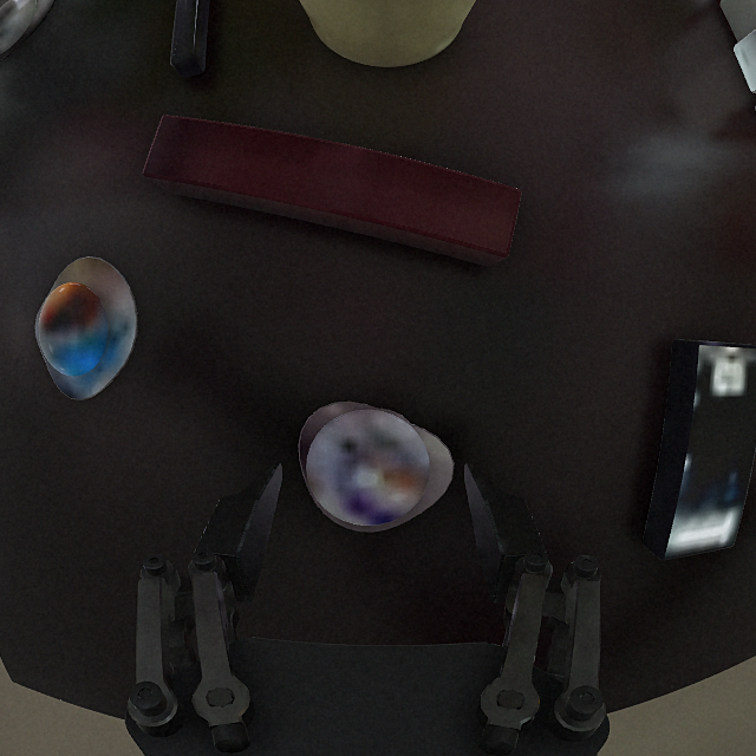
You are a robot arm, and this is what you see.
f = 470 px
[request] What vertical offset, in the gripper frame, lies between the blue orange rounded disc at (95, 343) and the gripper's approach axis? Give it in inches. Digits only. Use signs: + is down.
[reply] -1.6
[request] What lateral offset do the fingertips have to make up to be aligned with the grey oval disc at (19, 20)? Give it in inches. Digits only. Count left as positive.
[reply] 8.8
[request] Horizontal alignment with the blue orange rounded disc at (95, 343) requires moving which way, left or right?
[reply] left
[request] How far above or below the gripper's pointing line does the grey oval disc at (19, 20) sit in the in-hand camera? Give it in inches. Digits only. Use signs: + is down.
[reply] -9.2
